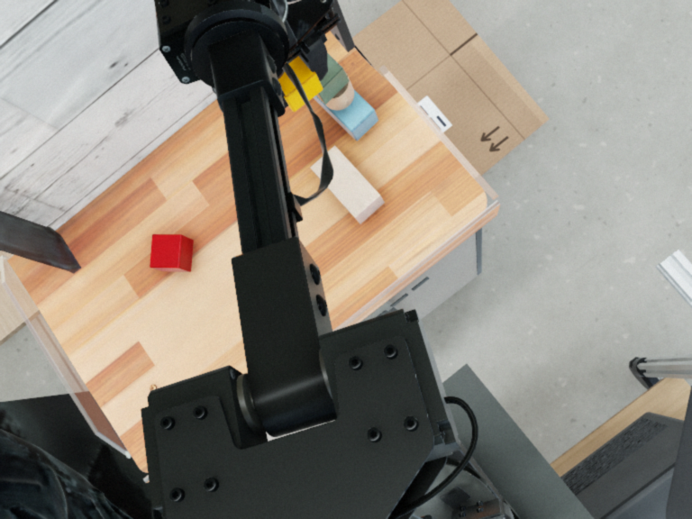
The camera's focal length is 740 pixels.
**Question:** What's the camera depth reading for the blue block at x=354, y=116?
A. 649 millimetres
B. 320 millimetres
C. 158 millimetres
**Answer:** A.

**Question:** How long would a straight line from the blue block at x=354, y=116 to the natural wood cylinder at x=345, y=93 be, in mm?
**Answer:** 29 millimetres.

**Question:** Based on this photo, what's the distance between the point at x=186, y=457 and the red cube at x=163, y=253?
A. 440 millimetres
B. 243 millimetres
**Answer:** A.

**Question:** In this image, is the red cube at x=163, y=253 over 1000 millimetres away from the camera?
A. Yes
B. No
**Answer:** B.

**Question:** Is distance camera to the point at x=344, y=381 smaller than 600 millimetres?
A. Yes
B. No
**Answer:** A.

